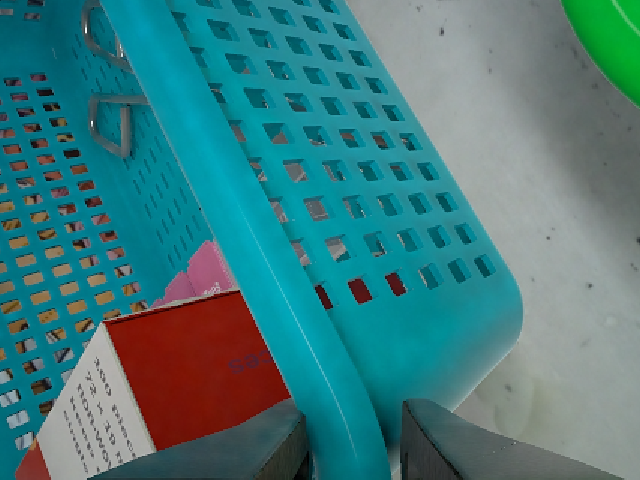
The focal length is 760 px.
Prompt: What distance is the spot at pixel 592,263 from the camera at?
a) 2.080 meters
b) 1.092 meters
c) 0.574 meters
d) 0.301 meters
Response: d) 0.301 meters

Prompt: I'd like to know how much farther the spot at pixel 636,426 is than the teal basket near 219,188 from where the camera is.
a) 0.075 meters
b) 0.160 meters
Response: b) 0.160 meters

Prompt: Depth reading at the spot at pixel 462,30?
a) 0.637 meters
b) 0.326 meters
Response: b) 0.326 meters

